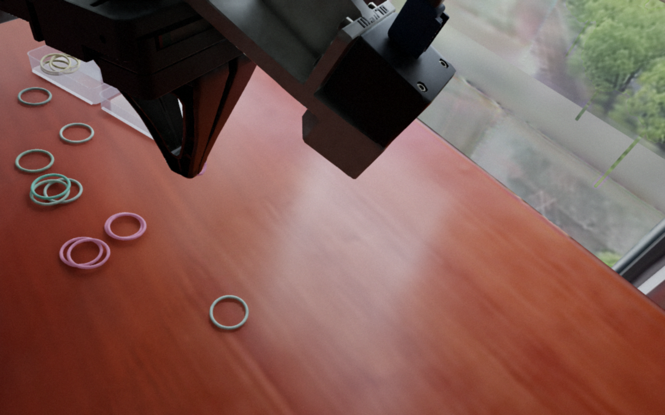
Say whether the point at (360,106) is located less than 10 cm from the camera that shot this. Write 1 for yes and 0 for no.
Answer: 0
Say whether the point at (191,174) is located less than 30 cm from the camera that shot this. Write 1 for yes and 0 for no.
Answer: 1
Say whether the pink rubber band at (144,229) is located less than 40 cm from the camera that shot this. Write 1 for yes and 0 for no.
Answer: 1
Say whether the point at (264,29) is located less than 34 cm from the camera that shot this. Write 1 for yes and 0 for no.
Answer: 1
